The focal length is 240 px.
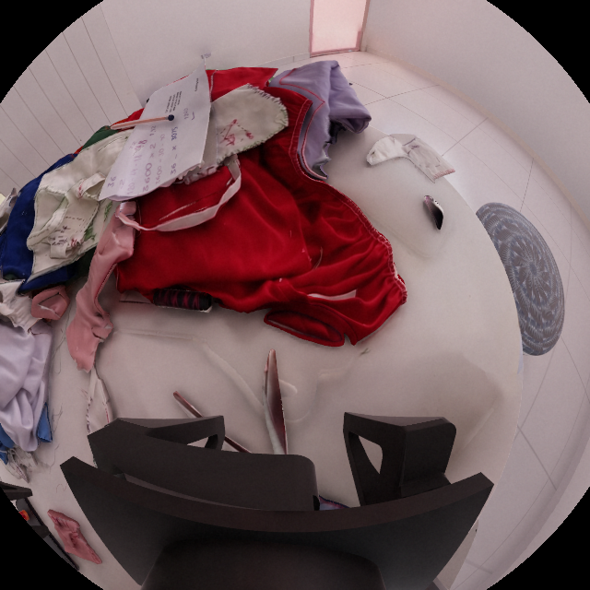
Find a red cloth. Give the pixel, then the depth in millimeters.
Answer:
[325, 262], 202 millimeters

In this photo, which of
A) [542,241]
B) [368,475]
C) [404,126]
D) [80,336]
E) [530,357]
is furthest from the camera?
[404,126]

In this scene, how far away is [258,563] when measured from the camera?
22 mm

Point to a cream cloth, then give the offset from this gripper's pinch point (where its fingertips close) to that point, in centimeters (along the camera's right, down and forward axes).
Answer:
(48, 198), offset (-28.4, -19.1, 3.3)

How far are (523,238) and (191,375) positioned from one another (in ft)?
3.36

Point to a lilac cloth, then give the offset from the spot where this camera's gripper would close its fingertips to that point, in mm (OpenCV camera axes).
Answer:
(336, 114), offset (51, -272, 80)

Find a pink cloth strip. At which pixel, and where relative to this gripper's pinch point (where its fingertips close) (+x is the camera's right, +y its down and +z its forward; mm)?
[84,348], offset (-213, -22, 52)

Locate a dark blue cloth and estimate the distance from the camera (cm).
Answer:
(26, 264), 14.9 cm

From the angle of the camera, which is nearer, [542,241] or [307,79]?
[307,79]

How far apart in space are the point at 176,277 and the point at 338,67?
1.154 feet

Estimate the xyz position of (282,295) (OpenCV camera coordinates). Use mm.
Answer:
(-10, 0, 190)

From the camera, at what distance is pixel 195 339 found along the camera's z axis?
197 mm

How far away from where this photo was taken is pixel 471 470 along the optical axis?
0.16 metres

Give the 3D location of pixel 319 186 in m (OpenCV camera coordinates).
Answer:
(0.024, -0.105, 0.217)

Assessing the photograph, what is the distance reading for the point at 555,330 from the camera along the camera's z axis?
19.27 inches

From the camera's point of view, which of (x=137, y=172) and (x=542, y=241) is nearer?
(x=137, y=172)

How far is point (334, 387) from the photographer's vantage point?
18.7 cm

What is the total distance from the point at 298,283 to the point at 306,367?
6.9 centimetres

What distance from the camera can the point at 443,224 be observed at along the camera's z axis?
23.8 centimetres

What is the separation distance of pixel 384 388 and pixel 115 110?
64.65 inches

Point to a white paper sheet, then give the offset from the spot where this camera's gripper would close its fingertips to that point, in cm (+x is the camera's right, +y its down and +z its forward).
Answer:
[142, 173], offset (-13.6, -19.1, 4.7)

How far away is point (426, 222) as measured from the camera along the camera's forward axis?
0.780ft

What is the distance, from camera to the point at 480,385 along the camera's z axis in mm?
184
